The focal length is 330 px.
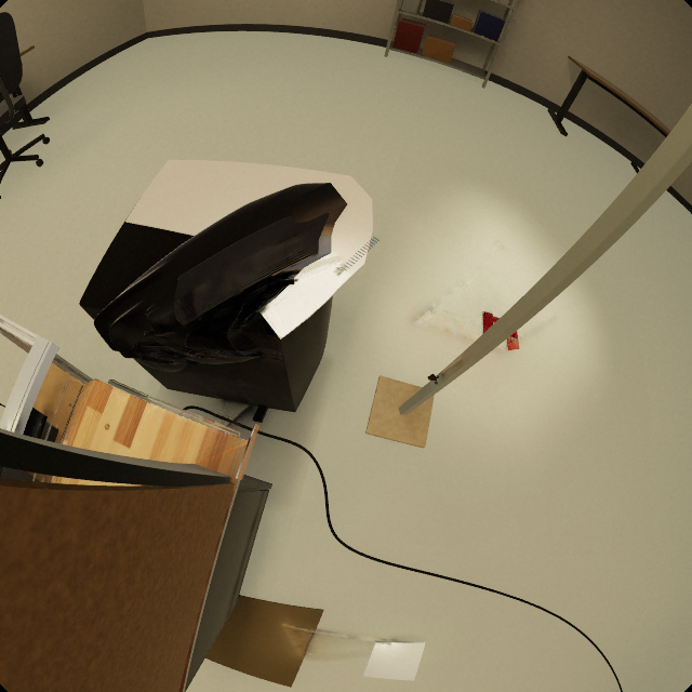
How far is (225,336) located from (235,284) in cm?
7.7

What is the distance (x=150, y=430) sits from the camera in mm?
354

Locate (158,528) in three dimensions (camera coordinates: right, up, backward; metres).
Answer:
(-0.110, -0.107, -0.153)

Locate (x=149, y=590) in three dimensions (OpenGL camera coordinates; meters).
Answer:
(-0.124, -0.154, -0.144)

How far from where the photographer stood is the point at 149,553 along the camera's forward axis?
5.64 inches

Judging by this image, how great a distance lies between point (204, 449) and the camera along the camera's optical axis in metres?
0.358

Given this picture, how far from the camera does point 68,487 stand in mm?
78

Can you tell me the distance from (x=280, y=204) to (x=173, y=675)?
70.8 cm

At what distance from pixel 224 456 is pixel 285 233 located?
363 millimetres

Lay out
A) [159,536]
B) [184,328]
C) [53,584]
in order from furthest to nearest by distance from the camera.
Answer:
[184,328], [159,536], [53,584]

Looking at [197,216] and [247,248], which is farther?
[197,216]

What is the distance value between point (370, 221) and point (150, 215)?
1.440ft

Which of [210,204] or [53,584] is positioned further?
[210,204]

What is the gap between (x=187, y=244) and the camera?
50.3 cm

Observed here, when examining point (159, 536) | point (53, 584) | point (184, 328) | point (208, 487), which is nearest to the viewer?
point (53, 584)

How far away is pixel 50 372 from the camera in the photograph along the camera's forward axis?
685 millimetres

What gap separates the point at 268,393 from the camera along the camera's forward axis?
0.774 metres

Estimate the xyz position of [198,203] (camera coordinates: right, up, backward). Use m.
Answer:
(-0.292, 0.281, -0.575)

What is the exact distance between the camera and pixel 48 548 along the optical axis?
0.204ft

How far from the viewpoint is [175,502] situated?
0.579 feet

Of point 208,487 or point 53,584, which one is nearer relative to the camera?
point 53,584

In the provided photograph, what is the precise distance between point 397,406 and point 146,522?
0.863 metres

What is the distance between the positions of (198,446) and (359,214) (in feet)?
1.616
